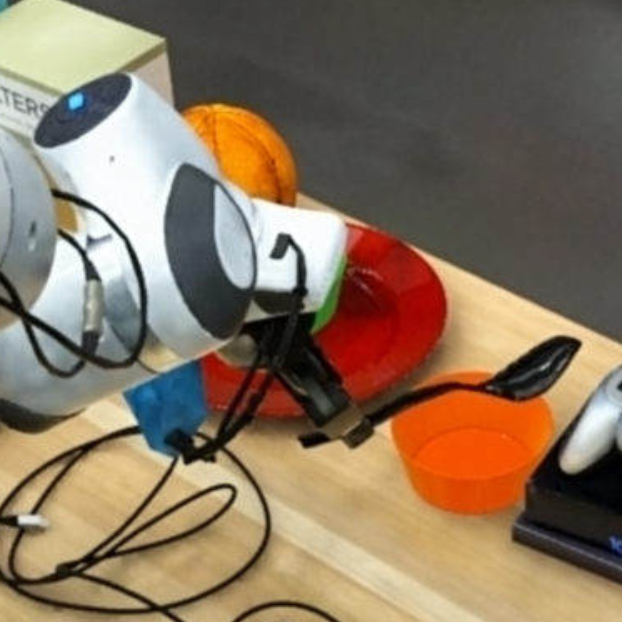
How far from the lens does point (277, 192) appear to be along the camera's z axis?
1617 mm

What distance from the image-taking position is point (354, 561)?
1353mm

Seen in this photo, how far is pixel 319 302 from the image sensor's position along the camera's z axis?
117.0 centimetres

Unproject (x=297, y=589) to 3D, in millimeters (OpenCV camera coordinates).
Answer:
(-9, 196, 1335)

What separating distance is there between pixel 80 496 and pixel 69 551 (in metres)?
0.058

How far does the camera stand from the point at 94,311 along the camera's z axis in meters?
0.988

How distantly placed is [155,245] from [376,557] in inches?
15.10

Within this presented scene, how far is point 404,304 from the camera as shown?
5.116 feet

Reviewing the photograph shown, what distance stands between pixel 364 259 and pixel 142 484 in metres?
0.303

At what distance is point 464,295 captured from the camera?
1.589 metres

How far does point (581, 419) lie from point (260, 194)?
412mm

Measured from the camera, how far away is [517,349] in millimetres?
1528

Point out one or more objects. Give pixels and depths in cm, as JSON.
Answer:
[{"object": "black serving spoon", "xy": [544, 361], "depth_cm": 137.4}]

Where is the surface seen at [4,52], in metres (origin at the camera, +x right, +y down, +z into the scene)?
(-0.261, -0.220, 1.643)

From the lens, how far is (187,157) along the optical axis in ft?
3.721
